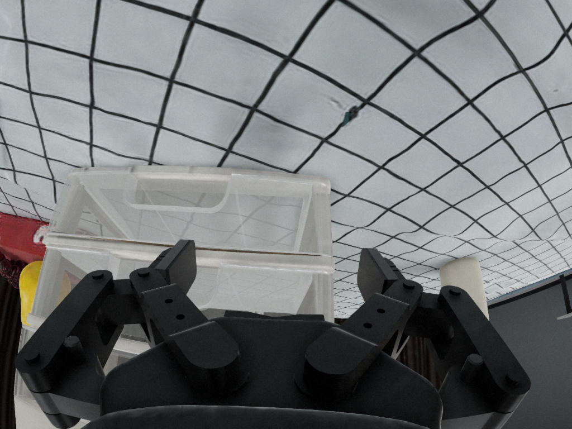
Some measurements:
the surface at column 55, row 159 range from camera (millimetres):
188
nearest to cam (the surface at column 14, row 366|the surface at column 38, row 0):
surface at column 38, row 0
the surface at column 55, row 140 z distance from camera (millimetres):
168
